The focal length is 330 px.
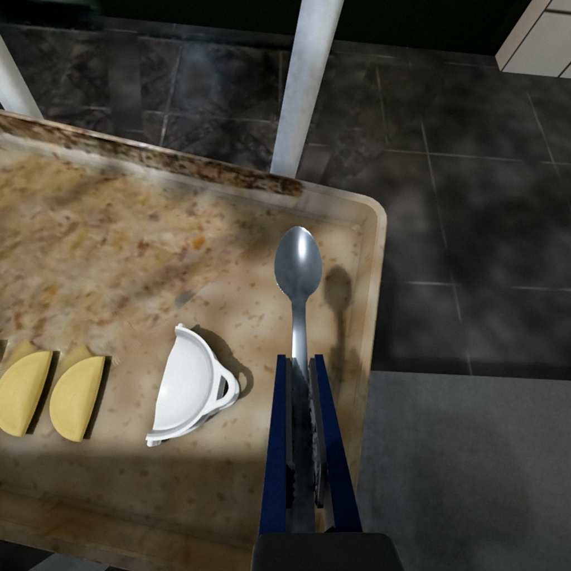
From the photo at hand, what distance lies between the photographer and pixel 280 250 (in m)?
0.174

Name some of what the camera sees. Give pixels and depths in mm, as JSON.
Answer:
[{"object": "raw pastry", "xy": [19, 388], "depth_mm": 229}, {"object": "white plastic dough press", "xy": [198, 368], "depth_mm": 236}]

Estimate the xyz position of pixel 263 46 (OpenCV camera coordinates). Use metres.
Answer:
(-0.071, -0.774, 1.066)

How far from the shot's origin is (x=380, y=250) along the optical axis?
0.920ft

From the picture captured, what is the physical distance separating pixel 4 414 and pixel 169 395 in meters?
0.114

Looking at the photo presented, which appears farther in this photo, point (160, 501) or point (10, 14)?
point (10, 14)

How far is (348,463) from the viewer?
217 millimetres

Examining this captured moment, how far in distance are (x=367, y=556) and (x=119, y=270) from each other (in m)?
0.286

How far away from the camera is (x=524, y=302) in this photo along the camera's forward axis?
0.794 metres

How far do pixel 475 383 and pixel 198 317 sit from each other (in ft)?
0.941

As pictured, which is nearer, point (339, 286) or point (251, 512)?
point (251, 512)

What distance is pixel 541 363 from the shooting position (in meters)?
0.739

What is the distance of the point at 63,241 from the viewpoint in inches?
11.41

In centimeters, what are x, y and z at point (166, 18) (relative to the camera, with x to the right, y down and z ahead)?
(-38.3, -85.8, 105.8)

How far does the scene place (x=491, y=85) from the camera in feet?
3.582

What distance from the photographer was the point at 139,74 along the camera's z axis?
970 millimetres

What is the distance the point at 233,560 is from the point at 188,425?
85 mm

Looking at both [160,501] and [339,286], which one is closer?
[160,501]
